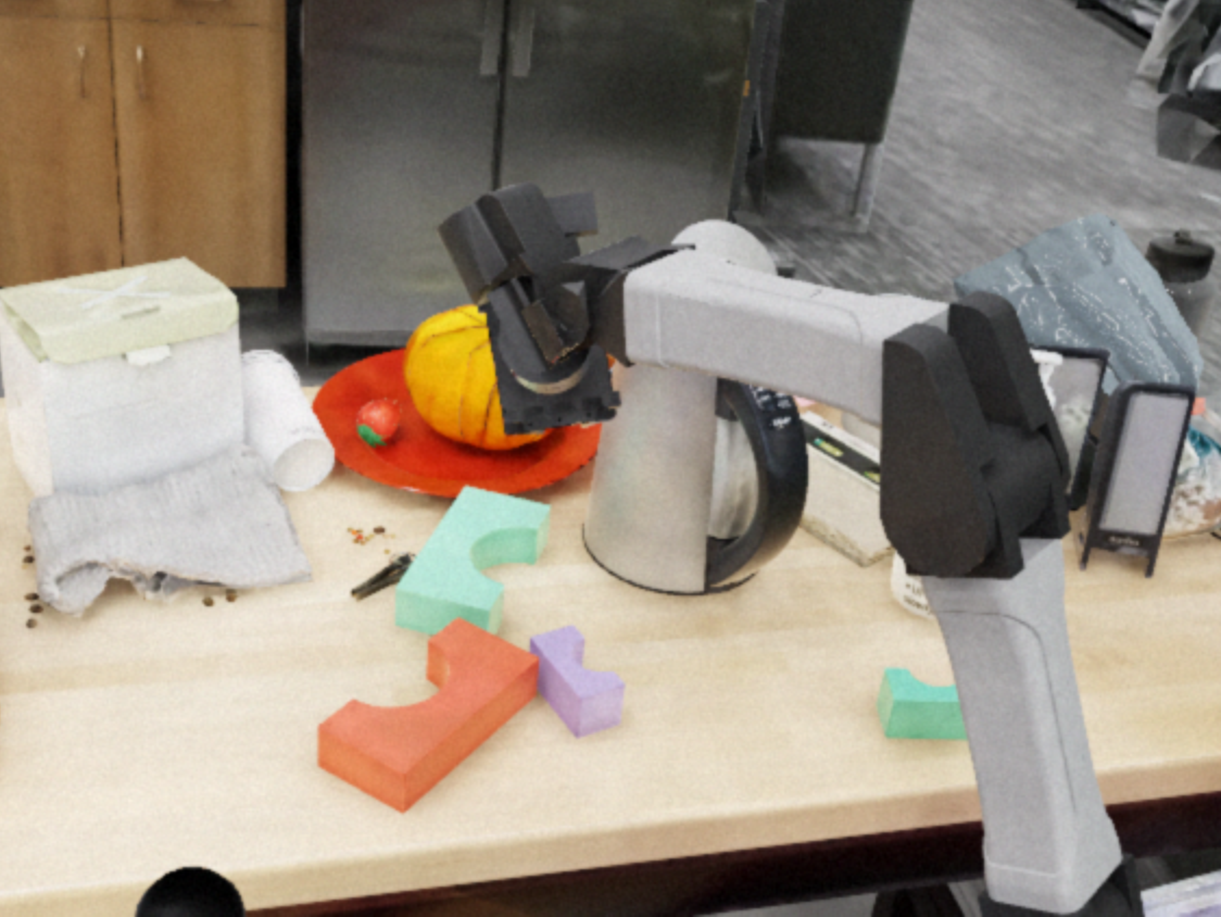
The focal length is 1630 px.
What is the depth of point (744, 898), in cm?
117.3
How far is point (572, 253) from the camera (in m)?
1.003
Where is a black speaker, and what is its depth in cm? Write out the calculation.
Position in the image: (1126, 492)
Edges: (1112, 551), (1154, 382)
Apparent size = √((1154 − 1112)² + (551 − 382)²) = 174 px
Physical size ≈ 15.3 cm
Depth = focal length × physical size / apparent size = 1630 × 15.3 / 174 = 143.3 cm
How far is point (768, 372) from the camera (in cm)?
88.3
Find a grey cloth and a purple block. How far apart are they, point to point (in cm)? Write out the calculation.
Grey cloth: pixel (174, 539), depth ≈ 124.4 cm
Purple block: pixel (568, 683), depth ≈ 113.7 cm
Offset across the image ≈ 32.0 cm
Depth offset = 124.4 − 113.7 = 10.7 cm
Straight-line distance = √(offset across the image² + depth offset²) = √(32.0² + 10.7²) = 33.7 cm
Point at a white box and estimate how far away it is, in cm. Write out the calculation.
Position in the image: (114, 335)
Edges: (6, 399), (241, 359)
Apparent size = √((241 − 6)² + (399 − 359)²) = 238 px
Physical size ≈ 18.7 cm
Depth = focal length × physical size / apparent size = 1630 × 18.7 / 238 = 128.1 cm
